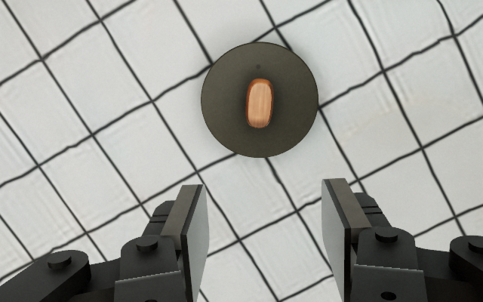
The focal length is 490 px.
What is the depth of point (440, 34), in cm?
24.7
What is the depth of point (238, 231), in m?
0.282
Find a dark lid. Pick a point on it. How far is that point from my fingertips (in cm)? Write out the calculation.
Where the fingertips would meet: at (264, 217), depth ≈ 15.0 cm
Dark lid: at (274, 109), depth ≈ 24.7 cm
Forward = object depth − fingertip depth = 24.7 − 15.0 = 9.7 cm
Right of the fingertips ≈ 0.9 cm
Down from the fingertips ≈ -4.1 cm
Distance = √(forward² + right² + down²) = √(9.7² + 0.9² + (-4.1)²) = 10.6 cm
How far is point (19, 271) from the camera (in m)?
0.293
